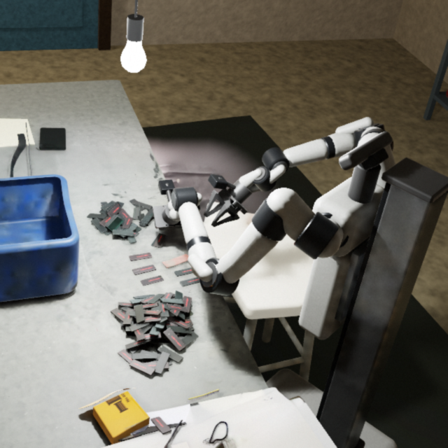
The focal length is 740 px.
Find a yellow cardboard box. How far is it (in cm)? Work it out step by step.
Position in the image: (110, 413)
Opposite edges: (101, 427), (139, 404)
Span in pixels = √((139 - 101)² + (427 - 404)²) = 44 px
Physical span ≈ 9.8 cm
Distance from the camera = focal length × physical span / span in pixels = 740 × 9.8 / 44 = 164.8 cm
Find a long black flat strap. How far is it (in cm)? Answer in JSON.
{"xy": [19, 150], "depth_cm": 253.2}
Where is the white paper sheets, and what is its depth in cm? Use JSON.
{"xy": [264, 425], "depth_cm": 169.1}
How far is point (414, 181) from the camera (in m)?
1.629
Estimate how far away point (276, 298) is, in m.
2.248
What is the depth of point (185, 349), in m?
1.889
